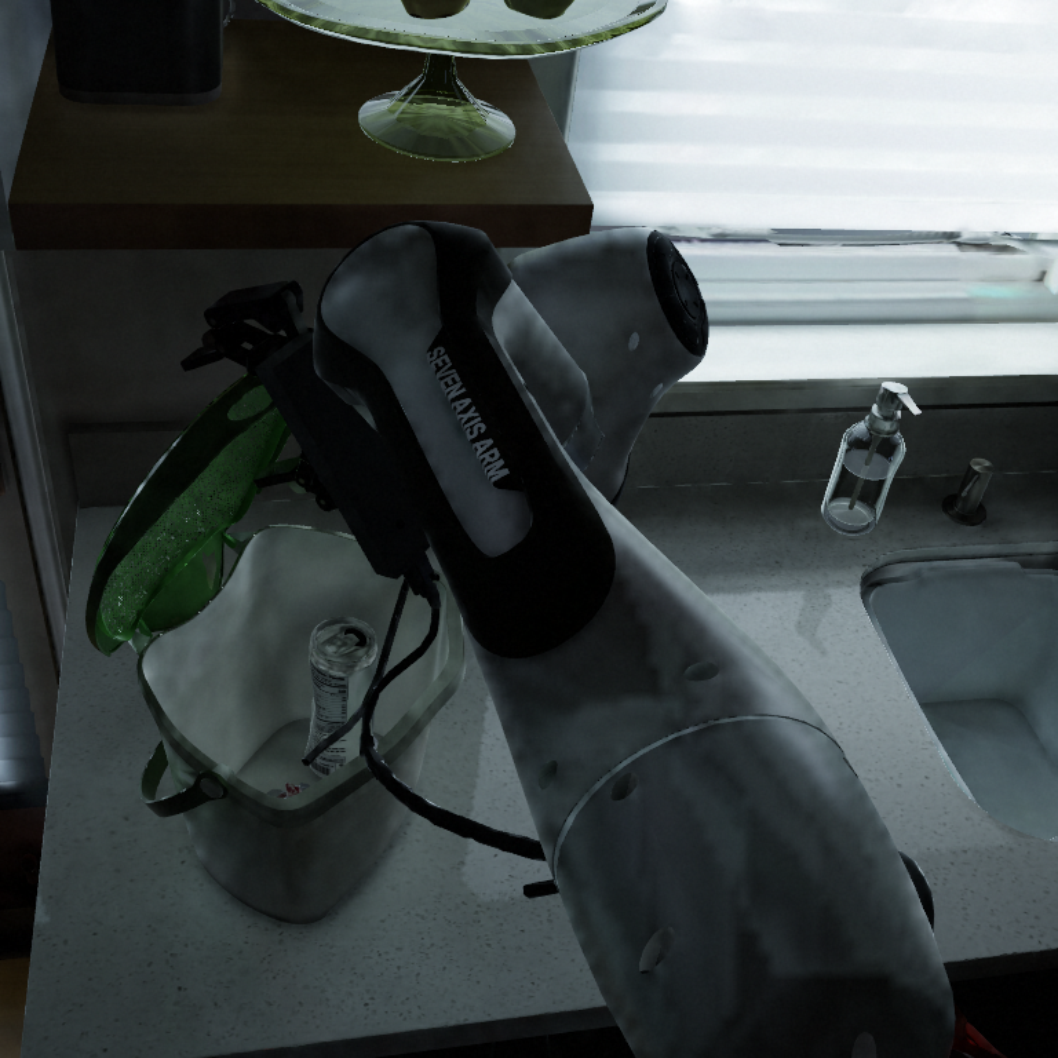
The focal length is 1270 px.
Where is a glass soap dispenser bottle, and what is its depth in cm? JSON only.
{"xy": [854, 482], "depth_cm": 143.2}
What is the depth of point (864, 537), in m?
1.479
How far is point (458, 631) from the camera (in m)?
1.025
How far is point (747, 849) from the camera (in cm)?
37.1
